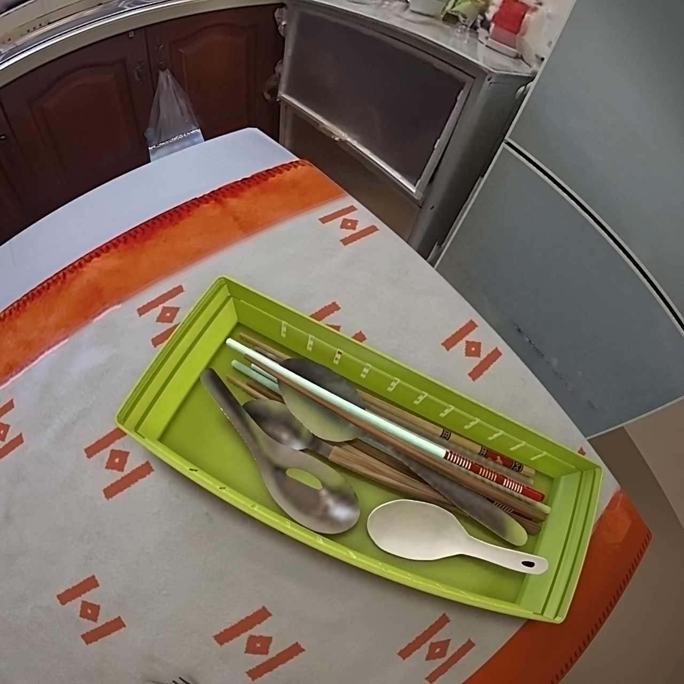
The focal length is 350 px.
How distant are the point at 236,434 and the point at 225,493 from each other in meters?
0.05

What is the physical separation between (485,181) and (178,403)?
640 mm

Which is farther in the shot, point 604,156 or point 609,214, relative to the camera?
point 609,214

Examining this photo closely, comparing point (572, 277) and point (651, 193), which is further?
point (572, 277)

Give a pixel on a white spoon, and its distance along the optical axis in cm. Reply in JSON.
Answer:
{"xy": [396, 523], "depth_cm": 19.8}

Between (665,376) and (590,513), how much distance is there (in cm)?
49.4

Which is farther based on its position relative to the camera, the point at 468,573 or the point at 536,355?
the point at 536,355

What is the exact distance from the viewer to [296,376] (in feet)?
0.69

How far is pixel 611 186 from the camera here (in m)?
0.39

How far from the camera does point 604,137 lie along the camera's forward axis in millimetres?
358

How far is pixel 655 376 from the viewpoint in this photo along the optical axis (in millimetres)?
461

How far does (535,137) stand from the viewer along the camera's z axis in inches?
17.85

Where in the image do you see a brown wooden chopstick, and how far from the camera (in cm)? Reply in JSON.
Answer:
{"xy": [405, 448], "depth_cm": 20.1}

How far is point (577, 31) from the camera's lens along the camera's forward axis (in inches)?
11.02

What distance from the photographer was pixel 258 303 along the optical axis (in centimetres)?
22.1

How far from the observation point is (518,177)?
1.725 feet

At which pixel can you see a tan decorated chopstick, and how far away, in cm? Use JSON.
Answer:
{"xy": [498, 457], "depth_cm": 22.4}

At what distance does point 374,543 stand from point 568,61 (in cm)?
64.1

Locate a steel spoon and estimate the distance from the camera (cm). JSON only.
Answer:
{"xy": [332, 517], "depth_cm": 19.3}

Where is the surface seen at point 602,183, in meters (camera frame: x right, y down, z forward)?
(0.406, -0.247, 0.403)

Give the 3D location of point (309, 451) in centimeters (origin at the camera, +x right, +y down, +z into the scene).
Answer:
(-2.1, 7.0, 21.6)
